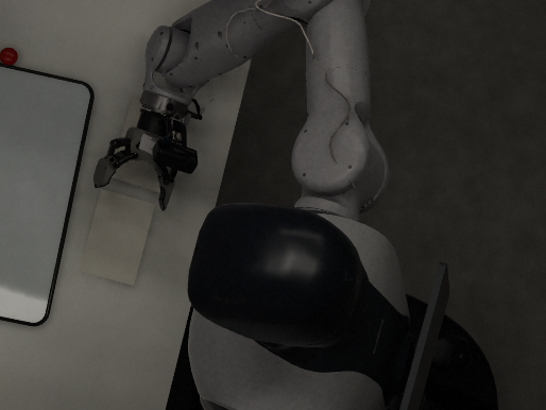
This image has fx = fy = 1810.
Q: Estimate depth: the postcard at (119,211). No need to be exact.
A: The z-distance from the camera to the postcard at (119,211) is 10 feet.
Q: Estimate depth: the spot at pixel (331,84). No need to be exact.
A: The z-distance from the camera to the spot at pixel (331,84) is 8 feet.
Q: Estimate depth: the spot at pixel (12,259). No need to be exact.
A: The z-distance from the camera to the spot at pixel (12,259) is 10 feet.
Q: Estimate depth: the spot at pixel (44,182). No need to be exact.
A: The z-distance from the camera to the spot at pixel (44,182) is 10 feet.
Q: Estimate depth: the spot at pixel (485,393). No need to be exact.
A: The z-distance from the camera to the spot at pixel (485,393) is 11 feet.
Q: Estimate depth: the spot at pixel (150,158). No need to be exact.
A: The z-distance from the camera to the spot at pixel (150,158) is 9 feet.
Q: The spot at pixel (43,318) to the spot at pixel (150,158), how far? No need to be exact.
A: Measured point to point, the spot at pixel (43,318) and the spot at pixel (150,158) are 1 foot apart.
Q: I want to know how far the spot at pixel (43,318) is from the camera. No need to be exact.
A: The distance between the lens and the spot at pixel (43,318) is 10 feet.
